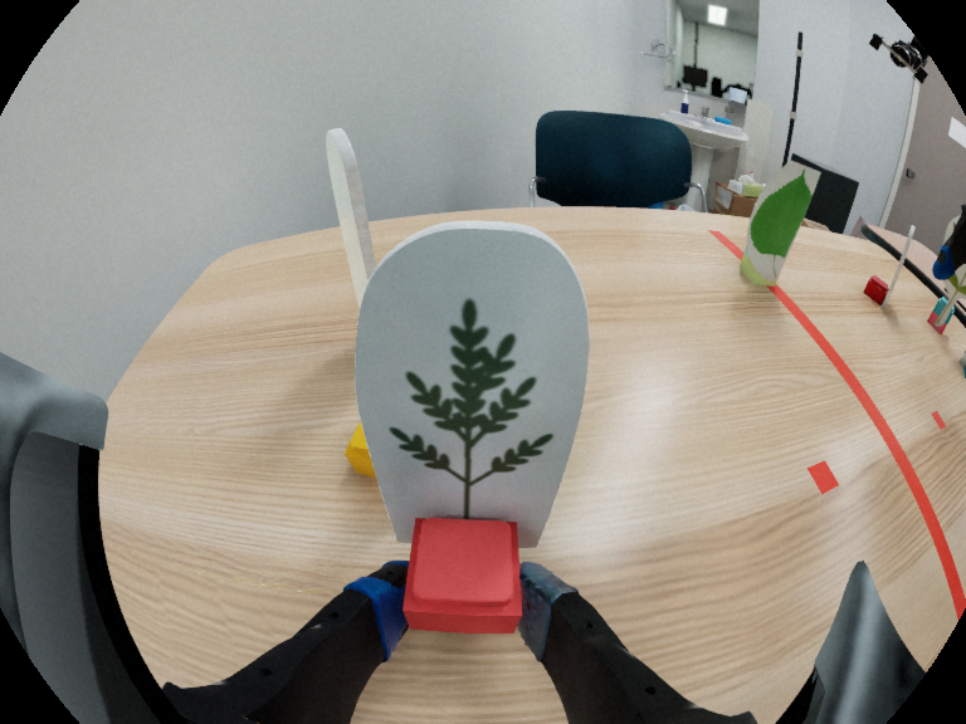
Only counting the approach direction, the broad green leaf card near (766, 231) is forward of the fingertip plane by 7 inches.
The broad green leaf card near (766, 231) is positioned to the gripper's right.
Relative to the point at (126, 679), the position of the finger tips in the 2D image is higher.
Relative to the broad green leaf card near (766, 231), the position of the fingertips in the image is lower.
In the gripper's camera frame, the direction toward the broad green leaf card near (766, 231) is up.
